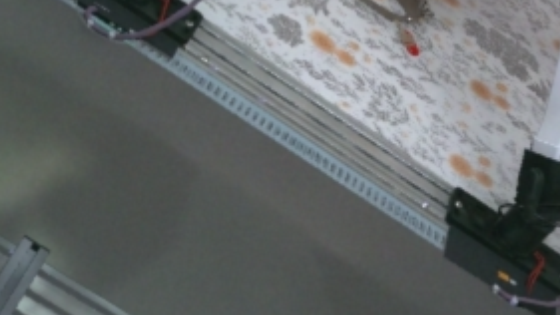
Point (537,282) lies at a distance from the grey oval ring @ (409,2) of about 0.5m.
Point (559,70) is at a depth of 1.7m.
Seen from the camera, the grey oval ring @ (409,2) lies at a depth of 2.0m.
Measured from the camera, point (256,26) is 1.8m away.
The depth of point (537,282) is 1.7m.
